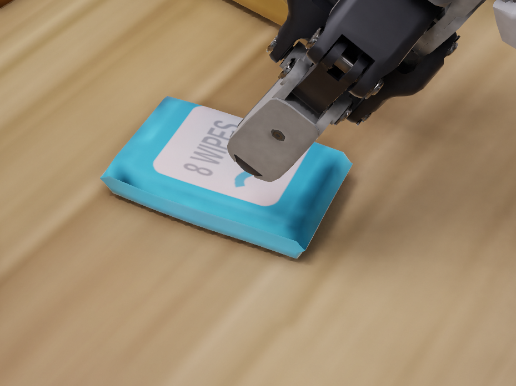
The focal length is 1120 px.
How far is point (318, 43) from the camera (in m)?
0.308
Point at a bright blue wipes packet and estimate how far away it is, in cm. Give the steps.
Pixel: (241, 207)
Endpoints: (128, 141), (328, 208)
Apparent size = sqrt((328 - 128)**2 + (208 - 141)**2) = 211 px
Actual size ~ 8.2 cm
Depth = focal length * actual size / apparent size = 1120 * 8.2 / 211 = 43.5 cm
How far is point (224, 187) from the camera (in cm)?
41.7
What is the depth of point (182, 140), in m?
0.435
